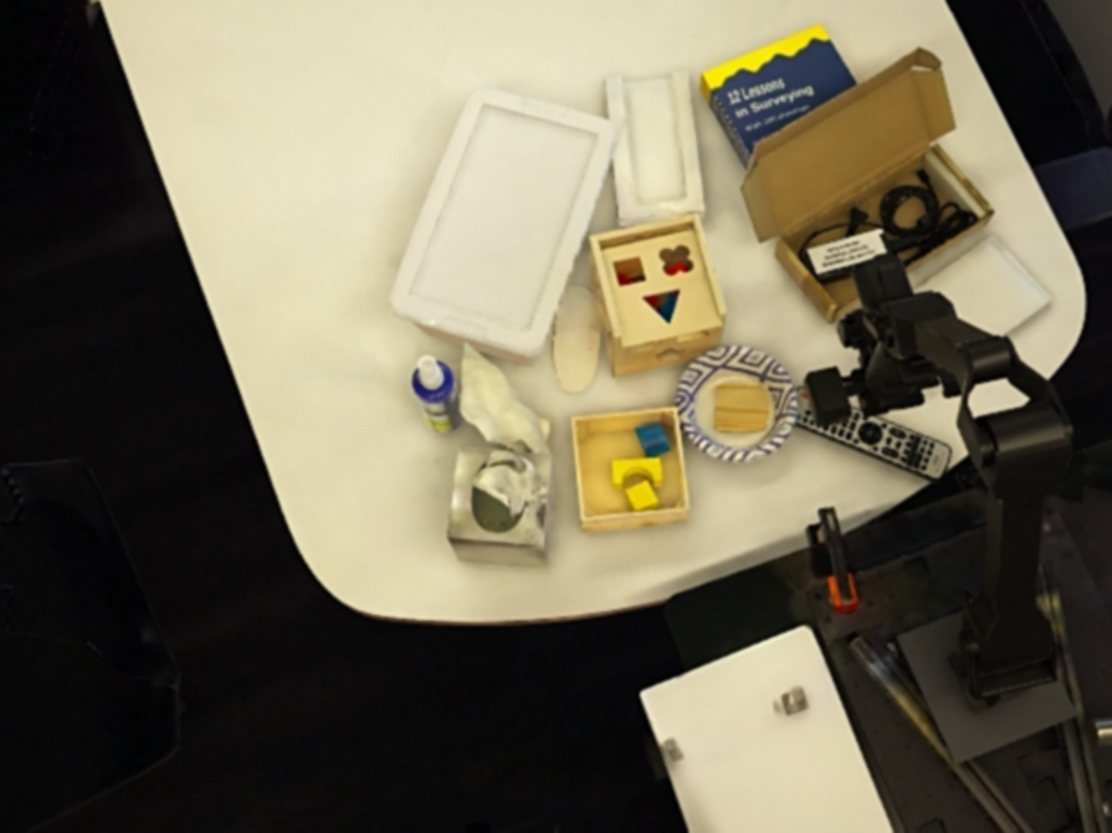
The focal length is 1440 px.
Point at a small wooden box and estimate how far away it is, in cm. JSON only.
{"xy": [601, 500], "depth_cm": 179.2}
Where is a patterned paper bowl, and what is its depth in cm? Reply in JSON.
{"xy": [734, 372], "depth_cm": 184.4}
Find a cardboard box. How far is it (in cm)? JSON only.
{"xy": [875, 155], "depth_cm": 188.5}
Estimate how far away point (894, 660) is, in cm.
153.6
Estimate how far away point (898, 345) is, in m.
1.46
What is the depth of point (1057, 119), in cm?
227.2
